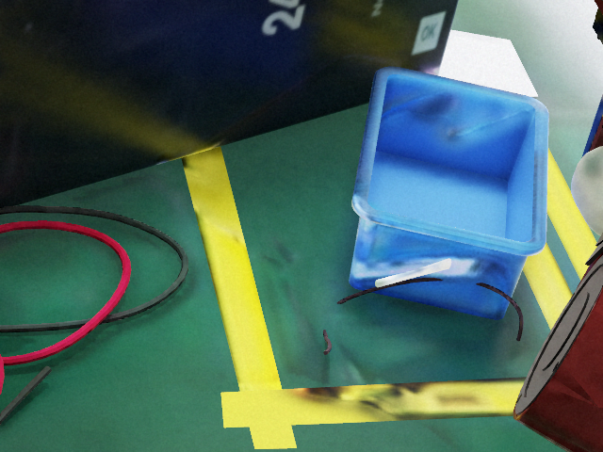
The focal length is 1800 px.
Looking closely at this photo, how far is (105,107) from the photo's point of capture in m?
0.936

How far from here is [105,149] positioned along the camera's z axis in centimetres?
95.5

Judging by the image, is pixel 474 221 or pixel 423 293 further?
pixel 474 221

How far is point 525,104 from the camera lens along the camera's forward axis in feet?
3.327

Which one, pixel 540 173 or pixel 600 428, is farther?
pixel 540 173

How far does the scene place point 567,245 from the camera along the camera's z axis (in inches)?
39.54

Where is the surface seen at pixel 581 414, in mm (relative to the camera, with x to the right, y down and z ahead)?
(85, 57, 546)

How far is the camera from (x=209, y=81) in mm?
976

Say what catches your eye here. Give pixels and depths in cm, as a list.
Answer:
- blue basket [489,165]: 103.7 cm

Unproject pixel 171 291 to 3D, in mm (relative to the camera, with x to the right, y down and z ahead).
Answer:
(-65, 33, 903)

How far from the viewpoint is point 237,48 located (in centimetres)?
97.5

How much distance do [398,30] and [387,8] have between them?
23mm

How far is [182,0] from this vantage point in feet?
3.038

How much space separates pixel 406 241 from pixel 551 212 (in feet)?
0.482

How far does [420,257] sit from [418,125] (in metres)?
0.134

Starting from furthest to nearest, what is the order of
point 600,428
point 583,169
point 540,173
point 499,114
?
1. point 499,114
2. point 540,173
3. point 583,169
4. point 600,428

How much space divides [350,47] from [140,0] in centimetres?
17.0

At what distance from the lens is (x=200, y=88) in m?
0.974
